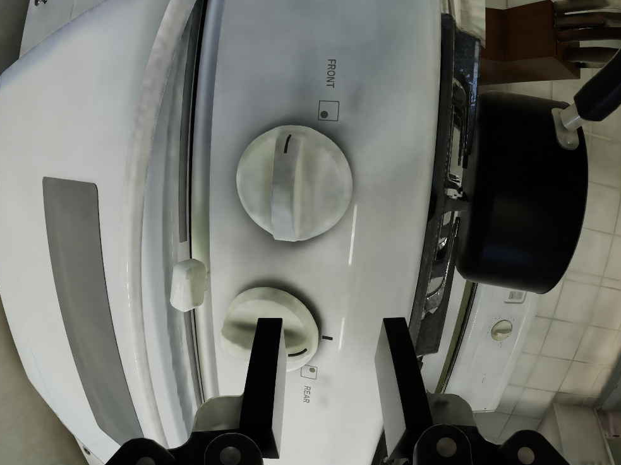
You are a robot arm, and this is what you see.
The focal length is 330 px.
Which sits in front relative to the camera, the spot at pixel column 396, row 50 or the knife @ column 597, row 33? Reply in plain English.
Looking at the spot at pixel column 396, row 50 and the knife @ column 597, row 33, the camera sits closer to the spot at pixel column 396, row 50.
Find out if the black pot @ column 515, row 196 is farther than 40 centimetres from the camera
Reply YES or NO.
NO
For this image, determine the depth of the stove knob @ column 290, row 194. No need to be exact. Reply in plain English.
The distance from the camera to the stove knob @ column 290, row 194 is 14 centimetres.
